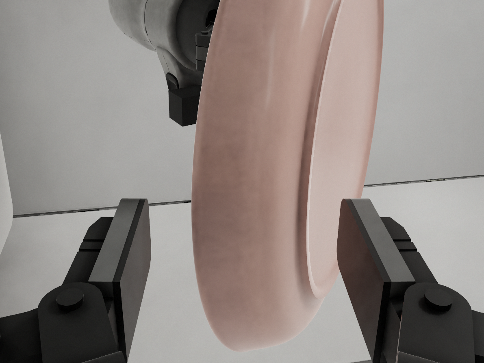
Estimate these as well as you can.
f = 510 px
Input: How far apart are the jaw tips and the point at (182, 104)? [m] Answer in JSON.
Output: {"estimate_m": 0.282}
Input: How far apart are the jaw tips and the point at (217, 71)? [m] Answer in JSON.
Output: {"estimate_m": 0.045}
